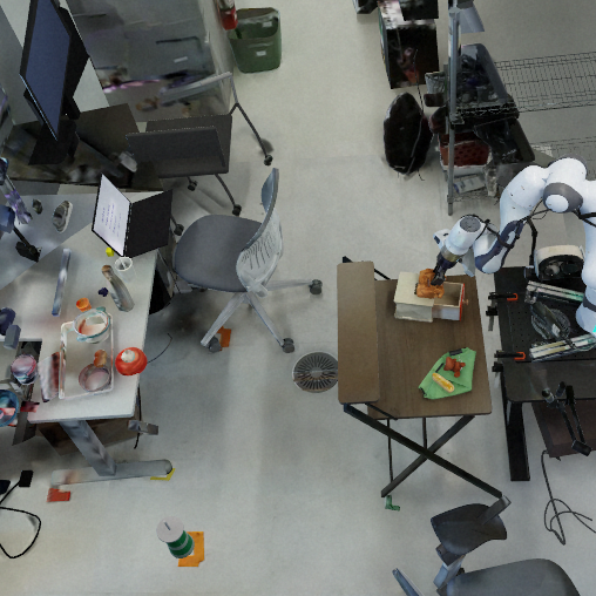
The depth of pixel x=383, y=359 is 3.17 m.
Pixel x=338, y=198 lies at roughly 4.65 m from the camera.
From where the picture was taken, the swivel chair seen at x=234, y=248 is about 3.93 m away.
